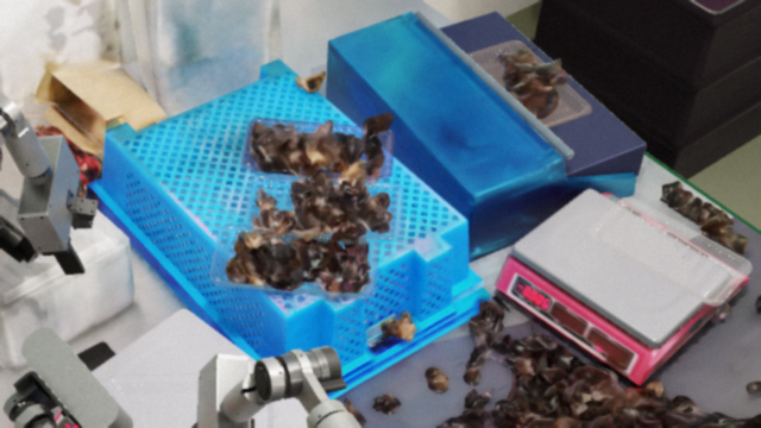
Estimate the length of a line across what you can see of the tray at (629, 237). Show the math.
Actual span ≈ 25.0 cm
Edges: (605, 213), (736, 287)
Span in the image = √((736 − 605)² + (287 − 213)²) = 150 px
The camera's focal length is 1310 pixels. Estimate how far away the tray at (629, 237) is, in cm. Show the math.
Depth = focal length × actual span / span in the image = 1310 × 25.0 / 150 = 218.3 cm
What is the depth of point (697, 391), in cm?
209.5
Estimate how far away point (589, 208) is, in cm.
223.9
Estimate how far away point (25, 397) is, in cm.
136.6
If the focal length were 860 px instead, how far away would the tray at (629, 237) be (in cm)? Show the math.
Depth = focal length × actual span / span in the image = 860 × 25.0 / 150 = 143.3 cm
